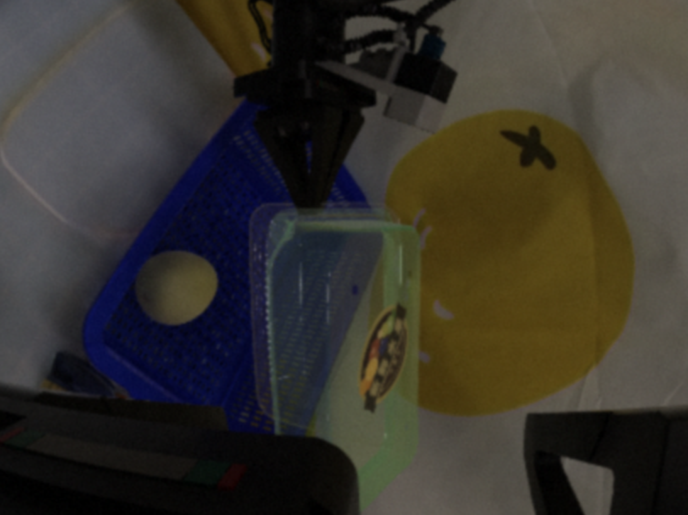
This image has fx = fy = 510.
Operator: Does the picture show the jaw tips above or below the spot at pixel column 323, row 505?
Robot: above
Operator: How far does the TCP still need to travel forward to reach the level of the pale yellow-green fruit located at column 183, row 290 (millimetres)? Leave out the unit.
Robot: 288
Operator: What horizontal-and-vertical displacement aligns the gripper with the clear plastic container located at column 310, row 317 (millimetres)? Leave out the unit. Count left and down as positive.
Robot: 35, -17
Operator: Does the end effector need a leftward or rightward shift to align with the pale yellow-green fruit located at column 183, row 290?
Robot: left
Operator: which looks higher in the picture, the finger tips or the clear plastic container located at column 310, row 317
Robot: the clear plastic container located at column 310, row 317
